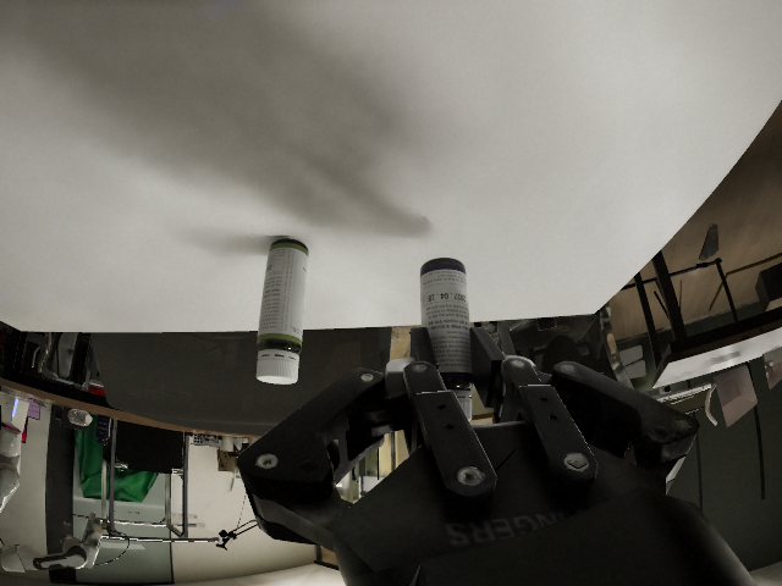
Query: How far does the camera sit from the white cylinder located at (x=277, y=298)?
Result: Somewhere near 18.3 cm.
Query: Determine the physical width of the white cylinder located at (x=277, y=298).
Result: My estimate is 2.3 cm.
